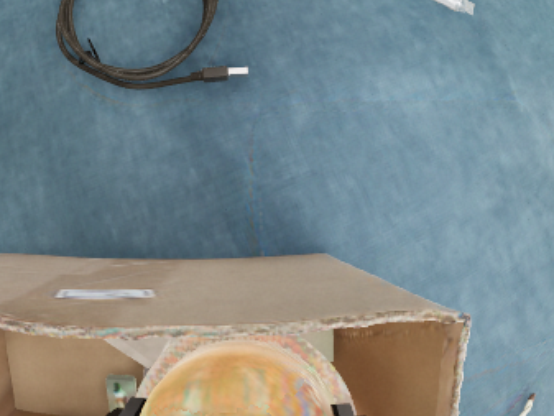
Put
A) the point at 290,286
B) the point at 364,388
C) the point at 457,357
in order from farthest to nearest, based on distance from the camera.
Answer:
the point at 364,388 > the point at 290,286 > the point at 457,357

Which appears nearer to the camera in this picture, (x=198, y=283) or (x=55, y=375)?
(x=198, y=283)

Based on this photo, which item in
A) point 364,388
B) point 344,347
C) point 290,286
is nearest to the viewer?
point 290,286

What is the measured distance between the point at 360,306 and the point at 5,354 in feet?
0.82

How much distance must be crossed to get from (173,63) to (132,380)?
8.18 inches

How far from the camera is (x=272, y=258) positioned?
0.863 ft

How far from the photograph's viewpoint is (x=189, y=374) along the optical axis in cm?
12.0

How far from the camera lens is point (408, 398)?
16.2 centimetres

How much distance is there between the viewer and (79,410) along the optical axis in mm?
251

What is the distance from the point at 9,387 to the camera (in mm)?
237

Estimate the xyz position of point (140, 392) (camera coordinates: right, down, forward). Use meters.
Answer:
(-0.056, 0.078, 0.158)

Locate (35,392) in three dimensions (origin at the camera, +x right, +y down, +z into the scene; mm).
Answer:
(-169, 136, 245)

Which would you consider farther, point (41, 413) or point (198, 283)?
point (41, 413)

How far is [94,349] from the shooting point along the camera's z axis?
25.2cm

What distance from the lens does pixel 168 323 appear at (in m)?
0.12

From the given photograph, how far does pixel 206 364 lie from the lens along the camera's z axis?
0.407 ft

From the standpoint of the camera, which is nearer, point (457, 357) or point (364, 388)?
point (457, 357)

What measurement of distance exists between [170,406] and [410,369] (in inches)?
3.97

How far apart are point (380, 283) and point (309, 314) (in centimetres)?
6.2

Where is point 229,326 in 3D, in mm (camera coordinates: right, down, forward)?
(-13, 33, 114)

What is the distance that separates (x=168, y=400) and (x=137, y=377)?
16.7cm

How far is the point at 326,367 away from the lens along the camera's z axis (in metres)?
0.16

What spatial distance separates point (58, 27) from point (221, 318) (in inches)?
9.32
